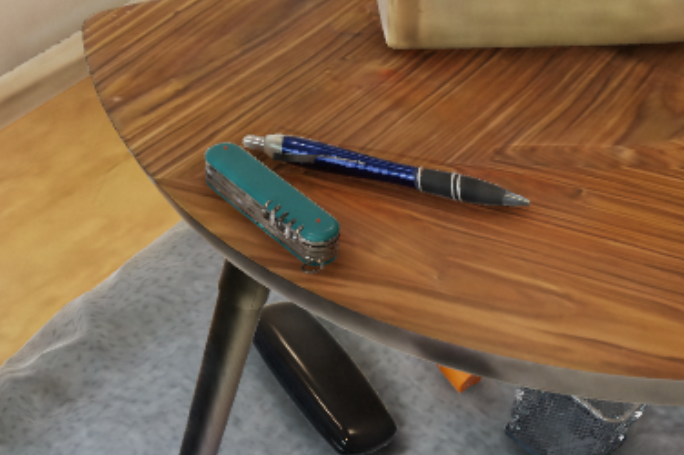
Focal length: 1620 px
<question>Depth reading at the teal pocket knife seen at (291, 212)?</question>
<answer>Roughly 72 centimetres</answer>
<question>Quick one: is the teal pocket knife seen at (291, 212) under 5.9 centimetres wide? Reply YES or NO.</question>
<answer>YES</answer>
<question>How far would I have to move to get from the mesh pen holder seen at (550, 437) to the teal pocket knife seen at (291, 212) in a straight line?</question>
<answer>Roughly 64 centimetres</answer>
